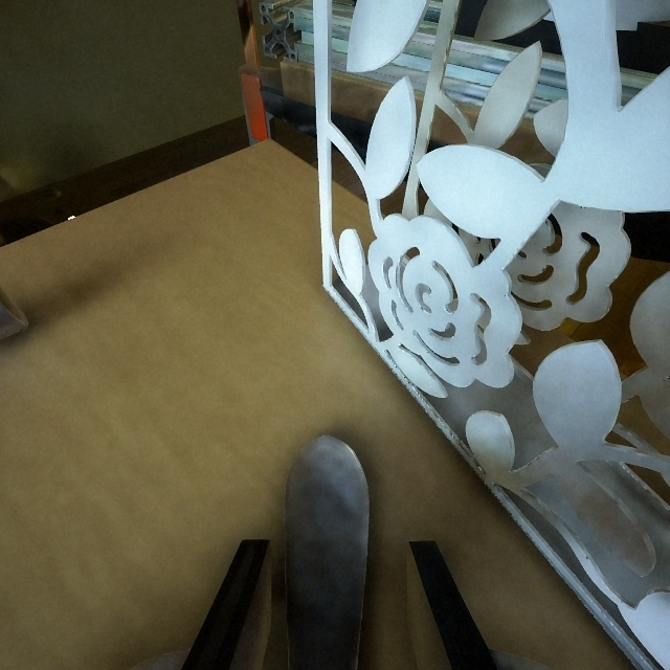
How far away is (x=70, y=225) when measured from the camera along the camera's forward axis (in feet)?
0.515

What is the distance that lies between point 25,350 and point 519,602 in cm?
18.3

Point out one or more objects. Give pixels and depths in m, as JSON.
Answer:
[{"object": "silver utensil", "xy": [333, 558], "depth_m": 0.083}, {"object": "white napkin holder", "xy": [579, 492], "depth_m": 0.066}]

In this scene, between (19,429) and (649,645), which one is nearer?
(649,645)

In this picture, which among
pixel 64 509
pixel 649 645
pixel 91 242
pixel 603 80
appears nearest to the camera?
pixel 603 80

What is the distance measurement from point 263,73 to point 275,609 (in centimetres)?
47.8

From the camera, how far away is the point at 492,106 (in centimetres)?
7.8

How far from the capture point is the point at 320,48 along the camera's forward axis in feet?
0.220

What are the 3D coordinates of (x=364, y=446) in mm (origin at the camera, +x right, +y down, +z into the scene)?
(10, 37, 104)

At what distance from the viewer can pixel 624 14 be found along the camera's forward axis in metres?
0.204

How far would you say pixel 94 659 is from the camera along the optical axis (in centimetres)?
7.6

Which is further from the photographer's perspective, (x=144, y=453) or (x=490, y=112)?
(x=144, y=453)

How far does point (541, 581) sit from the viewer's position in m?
0.086

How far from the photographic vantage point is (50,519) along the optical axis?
91 millimetres

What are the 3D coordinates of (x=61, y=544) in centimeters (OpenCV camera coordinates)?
(-7.7, 5.9, 8.8)

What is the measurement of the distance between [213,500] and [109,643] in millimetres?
37

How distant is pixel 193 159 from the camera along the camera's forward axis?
1500mm

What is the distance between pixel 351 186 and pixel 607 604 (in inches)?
60.12
